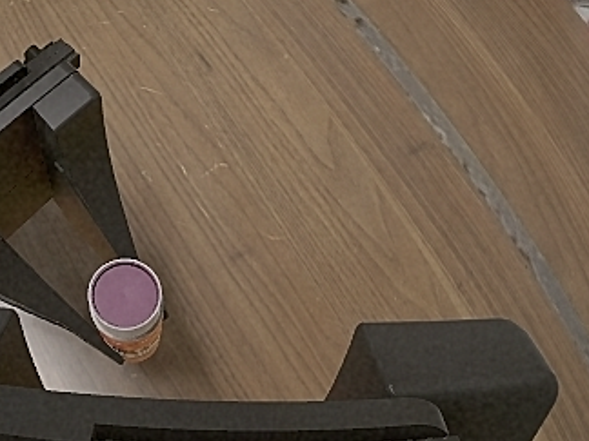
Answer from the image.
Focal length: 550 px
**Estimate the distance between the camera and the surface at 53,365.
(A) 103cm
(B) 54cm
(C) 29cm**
C

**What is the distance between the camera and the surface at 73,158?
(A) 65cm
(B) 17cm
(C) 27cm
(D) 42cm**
B

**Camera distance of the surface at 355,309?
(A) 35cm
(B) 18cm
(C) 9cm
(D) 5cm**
A

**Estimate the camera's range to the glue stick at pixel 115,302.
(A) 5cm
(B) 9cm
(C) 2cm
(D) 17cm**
D

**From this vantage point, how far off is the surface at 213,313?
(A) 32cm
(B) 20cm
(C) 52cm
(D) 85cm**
A

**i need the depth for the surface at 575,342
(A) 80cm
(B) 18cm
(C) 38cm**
C

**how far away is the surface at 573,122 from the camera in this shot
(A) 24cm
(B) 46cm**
B

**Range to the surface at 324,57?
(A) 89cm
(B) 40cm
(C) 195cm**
B

